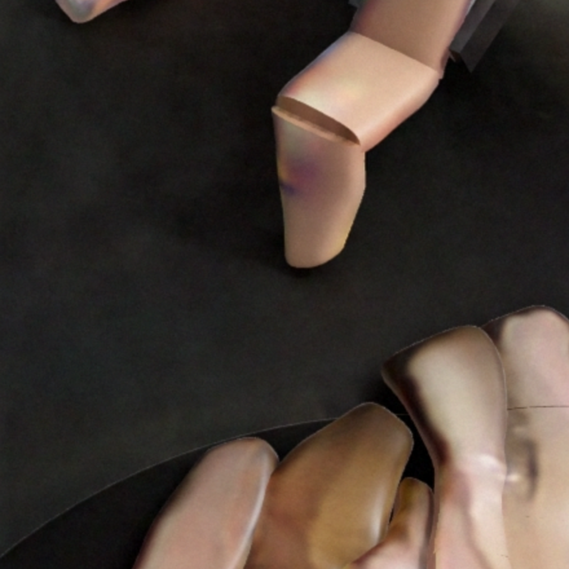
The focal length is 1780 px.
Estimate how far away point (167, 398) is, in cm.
52.3
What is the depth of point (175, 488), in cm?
49.8
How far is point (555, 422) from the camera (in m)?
0.51
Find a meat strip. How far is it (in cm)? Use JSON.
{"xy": [386, 54], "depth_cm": 56.4}
